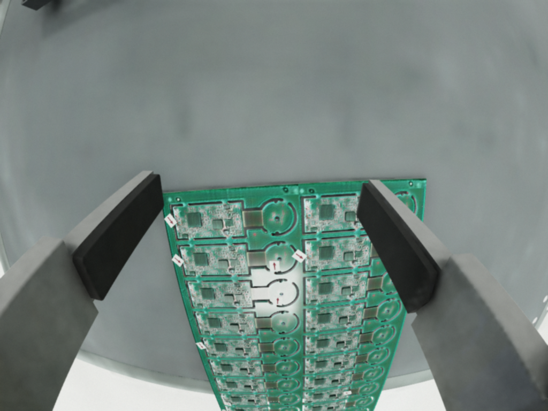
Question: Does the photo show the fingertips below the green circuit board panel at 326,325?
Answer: No.

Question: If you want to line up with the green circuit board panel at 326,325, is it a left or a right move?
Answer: I'm going with right.

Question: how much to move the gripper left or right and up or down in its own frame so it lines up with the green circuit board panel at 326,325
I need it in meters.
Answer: Go 0.036 meters right and 0.091 meters down.

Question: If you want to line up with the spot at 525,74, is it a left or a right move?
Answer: I'm going with right.

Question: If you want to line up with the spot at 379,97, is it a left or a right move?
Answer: I'm going with right.

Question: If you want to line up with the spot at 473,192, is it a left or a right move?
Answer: I'm going with right.

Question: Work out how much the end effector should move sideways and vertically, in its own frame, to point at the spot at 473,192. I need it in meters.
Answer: Move the gripper 0.123 meters right and 0.013 meters down.

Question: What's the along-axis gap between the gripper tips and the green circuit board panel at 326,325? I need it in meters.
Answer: That'd be 0.012 meters.

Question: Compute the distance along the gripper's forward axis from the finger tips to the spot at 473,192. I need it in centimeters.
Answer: Around 3.1 centimeters forward.

